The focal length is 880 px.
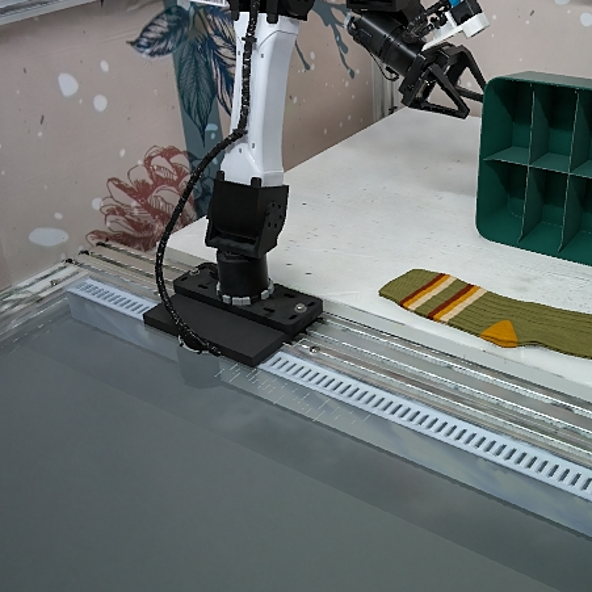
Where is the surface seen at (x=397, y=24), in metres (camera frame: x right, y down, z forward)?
(0.140, -0.378, 1.213)

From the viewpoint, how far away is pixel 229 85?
4.775ft

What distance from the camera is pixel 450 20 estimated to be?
1155 mm

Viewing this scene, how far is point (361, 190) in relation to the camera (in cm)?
142.0

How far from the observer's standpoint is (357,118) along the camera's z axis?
69.56 inches

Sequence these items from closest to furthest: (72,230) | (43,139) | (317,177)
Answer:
1. (43,139)
2. (72,230)
3. (317,177)

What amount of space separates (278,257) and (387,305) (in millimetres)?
203

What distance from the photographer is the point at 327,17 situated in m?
1.61

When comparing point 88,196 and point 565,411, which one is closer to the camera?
point 565,411

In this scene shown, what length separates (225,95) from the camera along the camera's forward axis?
4.768 feet

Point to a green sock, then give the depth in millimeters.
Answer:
[454,305], 1082 millimeters

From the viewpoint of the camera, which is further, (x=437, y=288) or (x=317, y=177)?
(x=317, y=177)

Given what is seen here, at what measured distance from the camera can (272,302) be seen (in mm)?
1082

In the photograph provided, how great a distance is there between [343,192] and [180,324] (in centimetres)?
47.0

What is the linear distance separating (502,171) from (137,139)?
0.54 metres

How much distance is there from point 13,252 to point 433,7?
2.145 ft

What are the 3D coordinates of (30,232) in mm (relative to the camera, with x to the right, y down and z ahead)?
(-361, -86, 1225)

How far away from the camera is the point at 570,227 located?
47.13 inches
